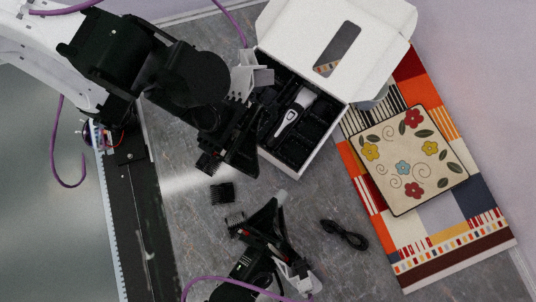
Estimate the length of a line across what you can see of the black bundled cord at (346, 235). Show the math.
Physical span ≈ 11.6 cm
Edge pixels: (319, 222), (368, 247)
Span in the image = √((368 - 319)² + (247 - 222)²) = 55 px
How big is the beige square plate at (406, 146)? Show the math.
Physical span ≈ 20.9 cm
Edge pixels: (386, 118), (433, 198)
Span in the image = √((433 - 386)² + (198 - 118)²) = 93 px
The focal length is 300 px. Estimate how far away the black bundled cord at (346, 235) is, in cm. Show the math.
Depth = focal length × physical span / span in the image = 300 × 11.6 / 55 = 63.3 cm
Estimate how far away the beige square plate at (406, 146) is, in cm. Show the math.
Depth = focal length × physical span / span in the image = 300 × 20.9 / 93 = 67.4 cm
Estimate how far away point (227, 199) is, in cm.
67.3
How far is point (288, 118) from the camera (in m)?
0.672
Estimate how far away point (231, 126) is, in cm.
42.1
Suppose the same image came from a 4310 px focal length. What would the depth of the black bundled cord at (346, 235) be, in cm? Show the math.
Depth = focal length × physical span / span in the image = 4310 × 11.6 / 55 = 909.0 cm
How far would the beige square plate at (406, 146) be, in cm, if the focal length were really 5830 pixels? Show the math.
Depth = focal length × physical span / span in the image = 5830 × 20.9 / 93 = 1310.2 cm
